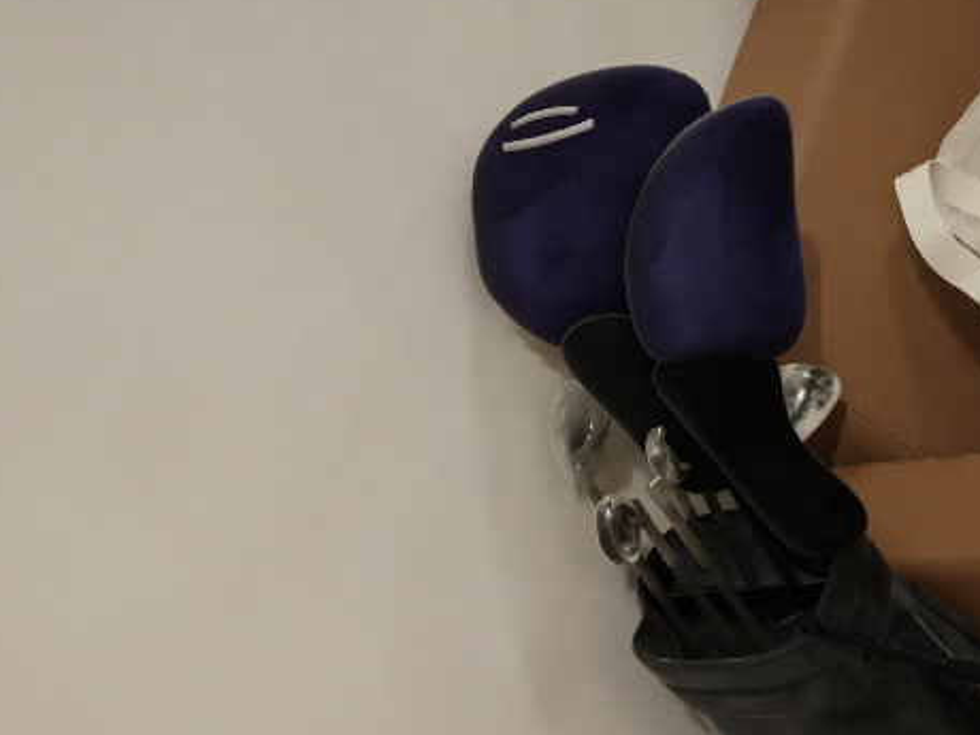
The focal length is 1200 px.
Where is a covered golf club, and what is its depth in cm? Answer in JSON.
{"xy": [699, 267], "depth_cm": 72.0}
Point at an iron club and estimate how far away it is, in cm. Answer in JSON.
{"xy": [614, 535], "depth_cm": 82.9}
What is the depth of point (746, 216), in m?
0.711
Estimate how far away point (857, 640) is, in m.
0.775
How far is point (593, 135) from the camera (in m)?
0.759
